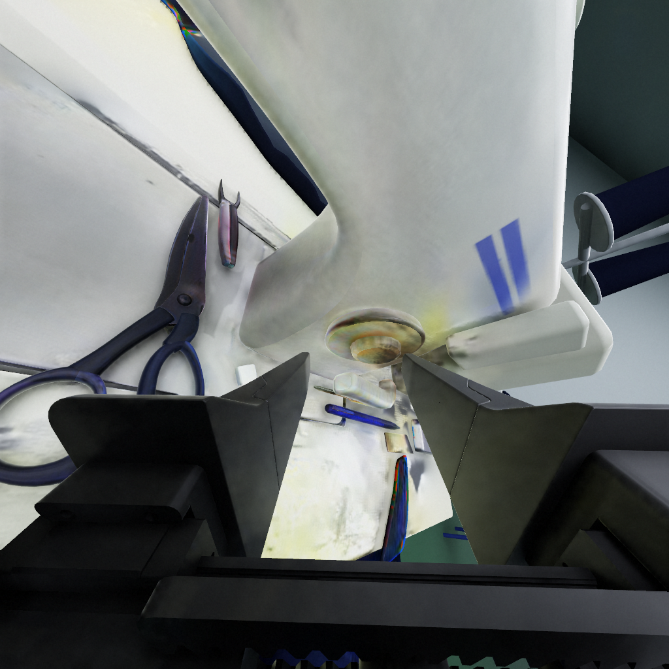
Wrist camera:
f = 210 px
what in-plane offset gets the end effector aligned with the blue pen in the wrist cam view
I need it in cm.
right 2.3 cm, down 13.7 cm
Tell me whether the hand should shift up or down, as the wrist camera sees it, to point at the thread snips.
up
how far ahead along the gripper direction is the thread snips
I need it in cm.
13.3 cm
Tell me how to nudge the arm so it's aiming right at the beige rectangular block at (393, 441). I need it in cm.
right 7.2 cm, down 20.2 cm
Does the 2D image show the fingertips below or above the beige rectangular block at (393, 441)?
above
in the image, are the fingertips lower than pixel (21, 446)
no
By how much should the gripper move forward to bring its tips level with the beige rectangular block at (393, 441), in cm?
13.4 cm
